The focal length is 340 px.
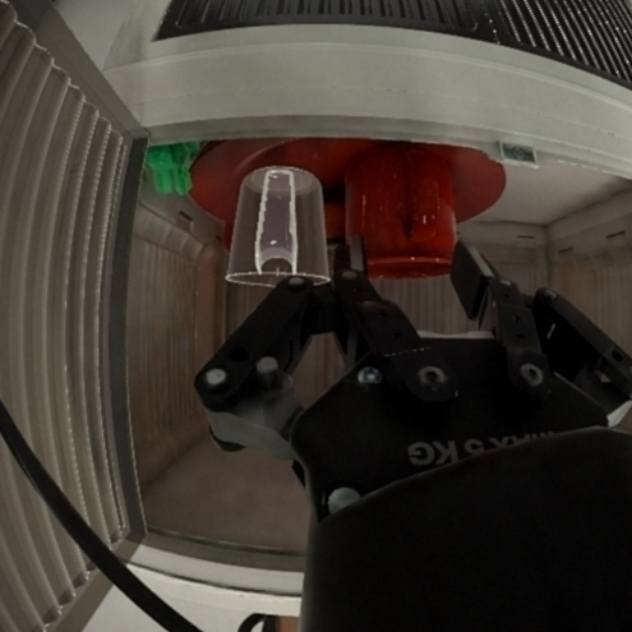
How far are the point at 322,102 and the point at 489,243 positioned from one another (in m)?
0.362

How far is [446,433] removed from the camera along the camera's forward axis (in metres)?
0.067

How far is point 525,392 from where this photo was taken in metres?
0.066

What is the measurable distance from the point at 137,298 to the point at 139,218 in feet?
0.183

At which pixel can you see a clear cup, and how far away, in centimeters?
(275, 253), 22.1 centimeters

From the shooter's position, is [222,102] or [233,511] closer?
[222,102]

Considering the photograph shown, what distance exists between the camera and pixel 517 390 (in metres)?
0.067

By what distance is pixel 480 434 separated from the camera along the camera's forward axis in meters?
0.066

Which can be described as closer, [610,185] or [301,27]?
[301,27]

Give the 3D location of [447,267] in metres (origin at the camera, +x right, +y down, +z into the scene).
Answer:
(0.101, -0.036, 0.248)

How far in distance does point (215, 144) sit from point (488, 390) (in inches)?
7.04

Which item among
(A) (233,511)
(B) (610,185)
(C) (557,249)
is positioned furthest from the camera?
(C) (557,249)

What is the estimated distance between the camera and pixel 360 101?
0.126m

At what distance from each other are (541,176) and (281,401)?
31.2 centimetres

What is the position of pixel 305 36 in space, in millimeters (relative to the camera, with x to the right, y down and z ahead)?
(-6, -135, 127)

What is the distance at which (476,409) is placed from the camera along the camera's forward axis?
0.072m

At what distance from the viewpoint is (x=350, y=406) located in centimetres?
7.4

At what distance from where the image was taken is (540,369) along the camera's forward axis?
0.231 feet
